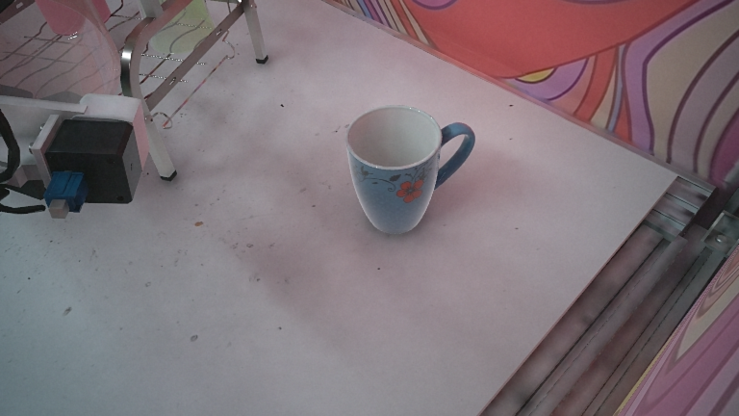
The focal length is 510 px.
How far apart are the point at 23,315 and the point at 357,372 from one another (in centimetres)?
30.2

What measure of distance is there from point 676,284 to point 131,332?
0.51 metres

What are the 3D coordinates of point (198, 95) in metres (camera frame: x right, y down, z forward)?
(-0.217, -0.142, 0.645)

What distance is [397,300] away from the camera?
17.27 inches

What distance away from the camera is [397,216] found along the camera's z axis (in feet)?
1.47

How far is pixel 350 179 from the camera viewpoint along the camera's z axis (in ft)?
1.76

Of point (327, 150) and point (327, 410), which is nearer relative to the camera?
point (327, 410)

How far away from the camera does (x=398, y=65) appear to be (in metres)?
0.67

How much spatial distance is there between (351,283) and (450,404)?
13.2 centimetres

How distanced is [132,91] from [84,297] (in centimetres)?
19.1

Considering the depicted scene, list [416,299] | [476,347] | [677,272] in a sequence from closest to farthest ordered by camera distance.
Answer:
[476,347], [416,299], [677,272]

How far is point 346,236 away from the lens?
48.7 cm

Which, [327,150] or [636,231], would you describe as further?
[327,150]

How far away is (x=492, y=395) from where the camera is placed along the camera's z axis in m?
0.38

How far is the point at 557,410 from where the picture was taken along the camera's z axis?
1.391 ft

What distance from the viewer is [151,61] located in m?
0.70

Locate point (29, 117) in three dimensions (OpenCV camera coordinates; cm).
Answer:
(-15.2, -4.1, 22.7)

